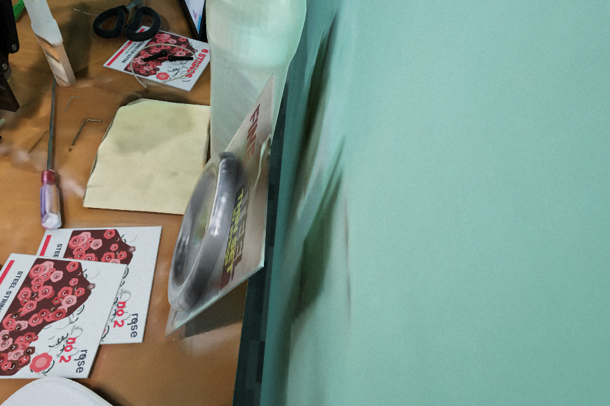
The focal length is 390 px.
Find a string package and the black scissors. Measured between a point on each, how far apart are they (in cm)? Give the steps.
String package: at (31, 315), depth: about 27.6 cm
Black scissors: at (131, 28), depth: about 47.4 cm
Gap in the image plane: about 29.7 cm
Depth gap = 47.4 - 27.6 = 19.8 cm
Total distance = sqrt(gap in the image plane^2 + depth gap^2) = sqrt(29.7^2 + 19.8^2) = 35.7 cm
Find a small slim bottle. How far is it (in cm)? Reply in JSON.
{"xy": [47, 23], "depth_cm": 36.5}
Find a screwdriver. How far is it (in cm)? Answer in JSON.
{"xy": [48, 211], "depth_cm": 31.3}
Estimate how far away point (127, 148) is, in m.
0.368
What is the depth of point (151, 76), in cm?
44.1
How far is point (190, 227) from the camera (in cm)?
29.0
